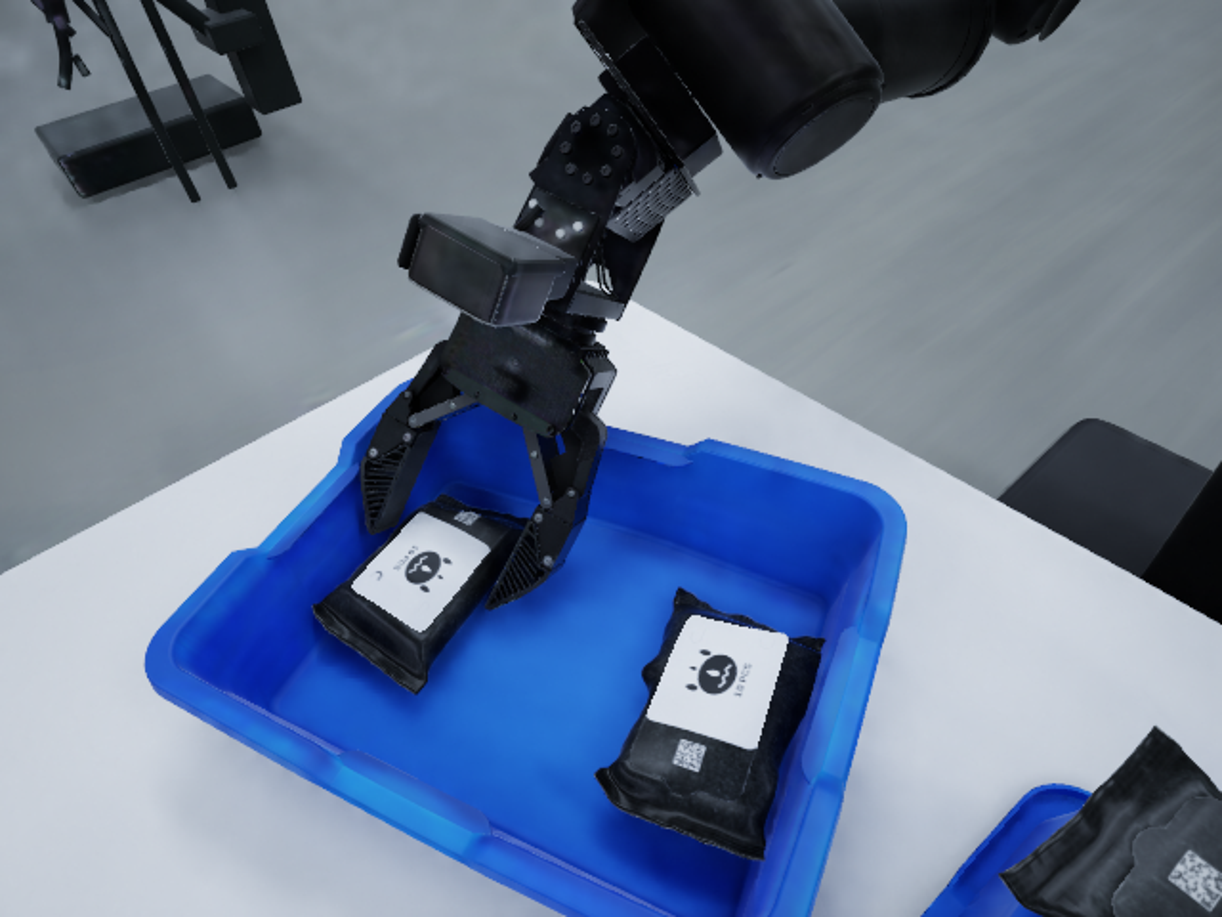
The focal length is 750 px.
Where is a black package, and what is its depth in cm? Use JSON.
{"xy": [422, 602], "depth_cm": 41.9}
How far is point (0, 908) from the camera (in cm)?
35.5
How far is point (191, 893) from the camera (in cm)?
35.2
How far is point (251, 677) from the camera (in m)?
0.400
